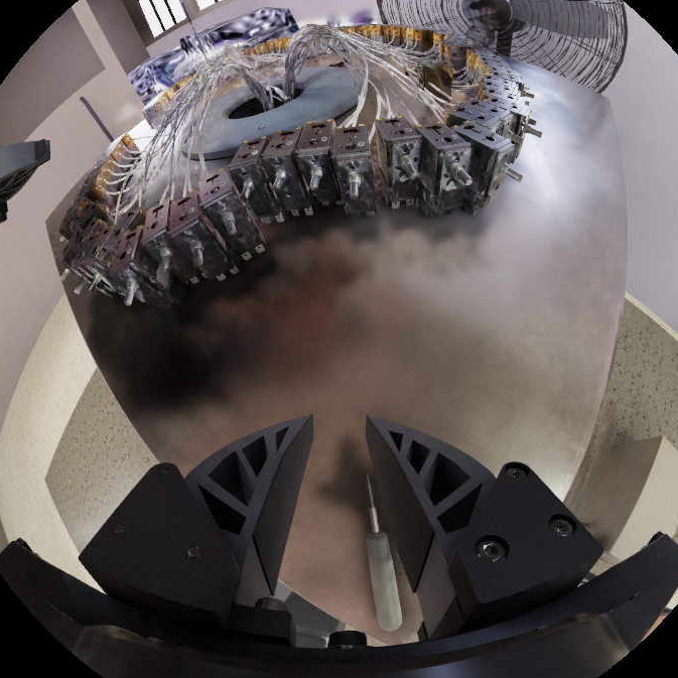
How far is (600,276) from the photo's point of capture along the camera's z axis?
6.38 inches

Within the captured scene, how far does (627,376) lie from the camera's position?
861 millimetres

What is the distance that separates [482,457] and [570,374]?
0.263 ft

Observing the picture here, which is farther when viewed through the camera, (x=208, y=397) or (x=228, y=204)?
(x=208, y=397)

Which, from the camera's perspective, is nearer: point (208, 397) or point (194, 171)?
point (208, 397)

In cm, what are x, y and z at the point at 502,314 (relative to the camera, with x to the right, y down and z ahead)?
(10.4, -1.5, 16.8)

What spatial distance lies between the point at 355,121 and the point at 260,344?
213mm

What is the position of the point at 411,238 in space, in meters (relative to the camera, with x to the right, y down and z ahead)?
(0.053, -0.073, 0.201)

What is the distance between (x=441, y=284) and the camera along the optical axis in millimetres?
183

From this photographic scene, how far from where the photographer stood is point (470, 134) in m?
0.145

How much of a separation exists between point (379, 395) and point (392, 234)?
0.118 meters

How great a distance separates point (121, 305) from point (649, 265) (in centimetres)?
175.5

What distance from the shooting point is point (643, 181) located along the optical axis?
0.557 metres

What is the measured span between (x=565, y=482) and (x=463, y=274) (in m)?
0.151

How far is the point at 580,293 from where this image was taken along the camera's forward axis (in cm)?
16.1

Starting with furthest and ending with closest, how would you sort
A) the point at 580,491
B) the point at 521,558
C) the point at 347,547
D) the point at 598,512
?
the point at 580,491 > the point at 598,512 > the point at 347,547 > the point at 521,558

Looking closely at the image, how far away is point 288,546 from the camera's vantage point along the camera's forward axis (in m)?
0.140

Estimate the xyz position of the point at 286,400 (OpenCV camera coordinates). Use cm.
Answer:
(-3.2, 3.7, 17.3)

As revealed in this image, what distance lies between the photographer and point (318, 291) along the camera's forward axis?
197mm

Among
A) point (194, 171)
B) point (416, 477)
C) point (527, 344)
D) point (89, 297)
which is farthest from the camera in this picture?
point (194, 171)

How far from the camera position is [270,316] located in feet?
0.646

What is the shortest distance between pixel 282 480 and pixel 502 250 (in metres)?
0.203
